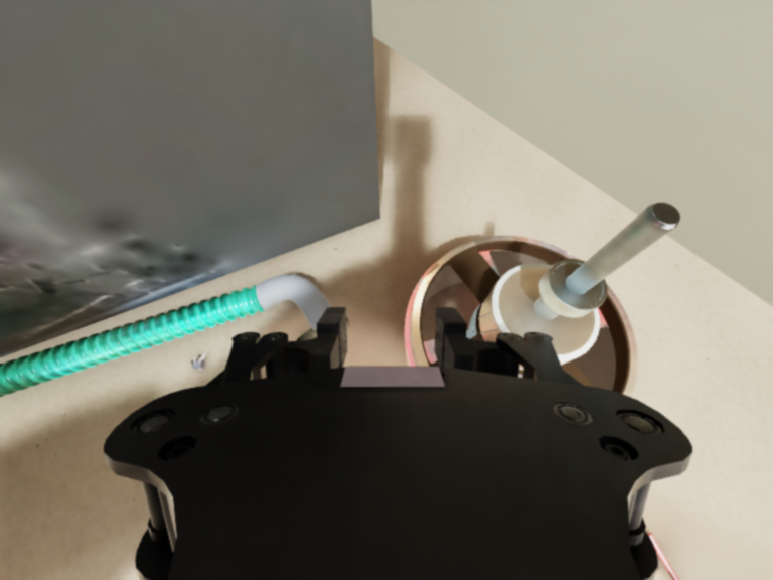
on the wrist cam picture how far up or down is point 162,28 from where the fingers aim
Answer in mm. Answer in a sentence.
Measured in the wrist cam image, point 162,28's vertical distance from the end effector's aim line is 122 millimetres up.

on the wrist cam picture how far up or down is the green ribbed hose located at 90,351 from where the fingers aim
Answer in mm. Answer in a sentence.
Measured in the wrist cam image, the green ribbed hose's vertical distance from the end effector's aim line is 64 millimetres down.

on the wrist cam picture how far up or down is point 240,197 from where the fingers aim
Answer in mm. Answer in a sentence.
Measured in the wrist cam image, point 240,197's vertical distance from the end effector's aim line is 51 millimetres up.

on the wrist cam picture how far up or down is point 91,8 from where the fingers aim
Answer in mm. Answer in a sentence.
Measured in the wrist cam image, point 91,8's vertical distance from the end effector's aim line is 122 millimetres up.

